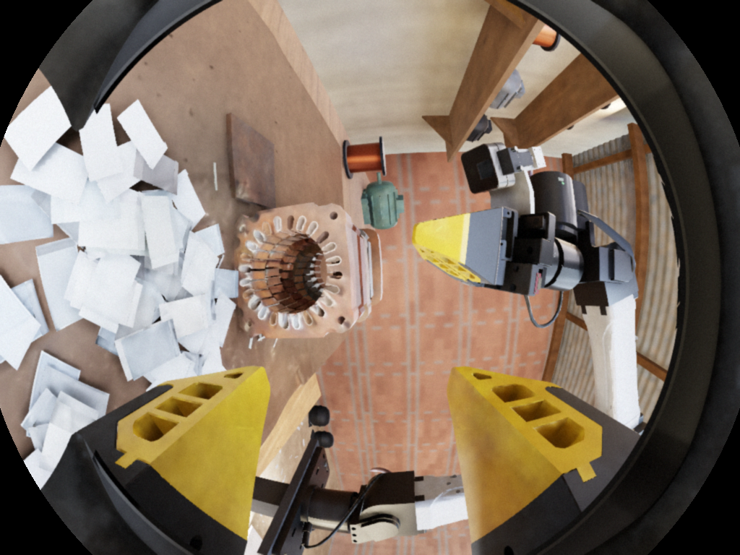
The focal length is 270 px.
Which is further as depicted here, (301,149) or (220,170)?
(301,149)

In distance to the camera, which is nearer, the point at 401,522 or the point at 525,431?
the point at 525,431

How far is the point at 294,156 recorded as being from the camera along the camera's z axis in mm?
380

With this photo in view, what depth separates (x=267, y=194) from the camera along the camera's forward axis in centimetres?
28.6

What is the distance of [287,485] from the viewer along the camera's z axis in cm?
28.1

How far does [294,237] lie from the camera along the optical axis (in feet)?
0.864

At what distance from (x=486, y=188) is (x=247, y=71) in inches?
11.38

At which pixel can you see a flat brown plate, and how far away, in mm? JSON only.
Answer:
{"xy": [245, 142], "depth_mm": 232}

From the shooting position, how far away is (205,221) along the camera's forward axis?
0.191 metres

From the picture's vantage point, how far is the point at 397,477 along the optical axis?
273 millimetres

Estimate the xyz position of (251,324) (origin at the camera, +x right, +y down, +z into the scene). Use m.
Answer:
(-0.115, 0.045, 0.241)

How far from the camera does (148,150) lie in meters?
0.112

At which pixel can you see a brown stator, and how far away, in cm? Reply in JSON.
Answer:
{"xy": [263, 314], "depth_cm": 23.6}

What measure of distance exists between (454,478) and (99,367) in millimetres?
358

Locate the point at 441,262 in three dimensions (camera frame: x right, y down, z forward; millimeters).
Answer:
(56, -12, 206)

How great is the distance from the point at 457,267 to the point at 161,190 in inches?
8.75

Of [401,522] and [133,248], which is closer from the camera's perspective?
[133,248]

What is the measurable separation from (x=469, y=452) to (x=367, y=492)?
28.6 cm

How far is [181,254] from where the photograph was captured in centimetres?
16.1
